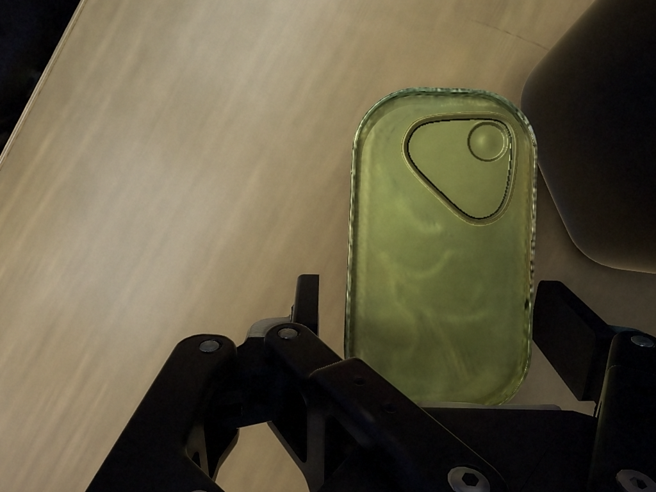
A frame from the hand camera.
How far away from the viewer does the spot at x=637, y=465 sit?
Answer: approx. 7.3 cm
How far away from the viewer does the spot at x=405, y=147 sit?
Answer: approx. 14.5 cm
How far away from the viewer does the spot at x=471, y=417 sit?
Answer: approx. 9.2 cm
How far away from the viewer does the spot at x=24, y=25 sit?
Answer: approx. 106.0 cm
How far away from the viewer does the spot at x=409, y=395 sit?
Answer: approx. 14.5 cm
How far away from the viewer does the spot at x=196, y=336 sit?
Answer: approx. 11.3 cm
